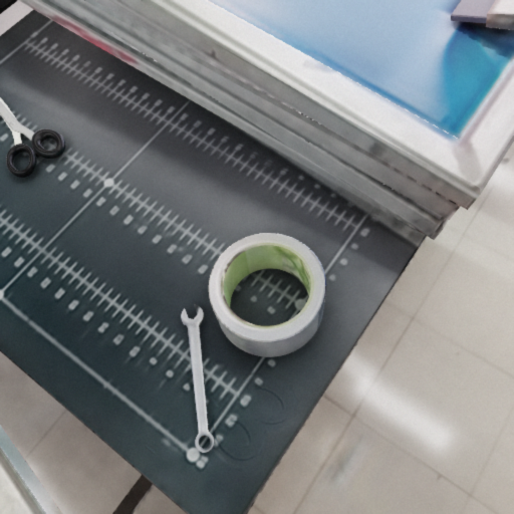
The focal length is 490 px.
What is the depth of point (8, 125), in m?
0.577
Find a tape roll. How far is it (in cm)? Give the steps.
Pixel: (304, 323)
Endpoints: (267, 232), (267, 357)
Size in pixels = 357 - 232 = 125 px
Actual size ≈ 10.9 cm
Distance = focal length * actual size / size in pixels = 490 * 10.9 / 125 = 42.7 cm
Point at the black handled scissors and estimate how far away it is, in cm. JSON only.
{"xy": [4, 112], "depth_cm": 58.5}
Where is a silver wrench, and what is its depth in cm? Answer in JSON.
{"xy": [190, 322], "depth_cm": 45.2}
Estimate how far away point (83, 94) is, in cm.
59.7
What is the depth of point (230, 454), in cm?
40.4
